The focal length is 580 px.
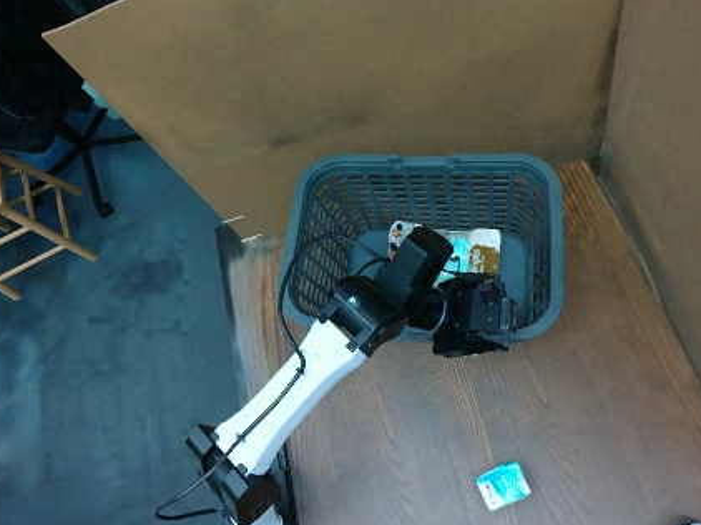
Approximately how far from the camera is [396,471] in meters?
1.08

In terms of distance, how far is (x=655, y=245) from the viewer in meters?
1.00

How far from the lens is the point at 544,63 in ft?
2.90

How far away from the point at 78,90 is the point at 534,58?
5.458 feet

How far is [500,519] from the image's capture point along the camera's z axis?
3.315ft

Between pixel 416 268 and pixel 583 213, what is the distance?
61.3 cm

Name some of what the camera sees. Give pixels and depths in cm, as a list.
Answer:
- grey plastic basket (519, 271): 111.5 cm

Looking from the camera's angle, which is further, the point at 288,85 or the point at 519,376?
the point at 519,376

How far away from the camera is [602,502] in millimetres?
982

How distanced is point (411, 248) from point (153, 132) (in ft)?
1.58

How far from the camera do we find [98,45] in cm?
73.9

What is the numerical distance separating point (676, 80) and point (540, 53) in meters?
0.22

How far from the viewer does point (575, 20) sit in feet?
2.64

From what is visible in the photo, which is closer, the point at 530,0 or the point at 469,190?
the point at 530,0

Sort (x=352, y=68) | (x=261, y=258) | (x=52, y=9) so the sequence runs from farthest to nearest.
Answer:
(x=52, y=9), (x=261, y=258), (x=352, y=68)

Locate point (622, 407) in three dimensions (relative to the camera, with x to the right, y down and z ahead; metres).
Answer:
(0.470, 0.250, 1.020)

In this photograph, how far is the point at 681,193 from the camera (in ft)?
2.68

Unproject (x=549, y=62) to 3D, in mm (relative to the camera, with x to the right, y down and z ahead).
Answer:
(312, -314, 883)
